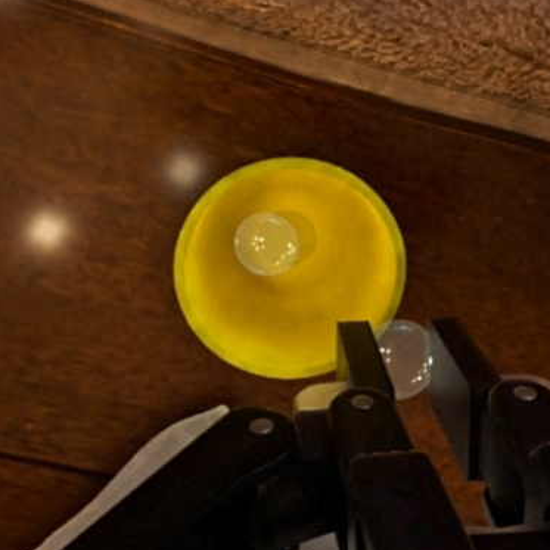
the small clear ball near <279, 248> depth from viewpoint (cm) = 19.9
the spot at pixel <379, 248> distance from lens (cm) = 19.3
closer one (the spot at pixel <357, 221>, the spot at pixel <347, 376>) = spot at pixel <347, 376>
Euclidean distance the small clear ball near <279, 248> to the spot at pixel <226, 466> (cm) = 10.0
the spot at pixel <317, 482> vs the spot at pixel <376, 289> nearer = spot at pixel <317, 482>
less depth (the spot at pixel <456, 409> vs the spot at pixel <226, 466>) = spot at pixel <226, 466>
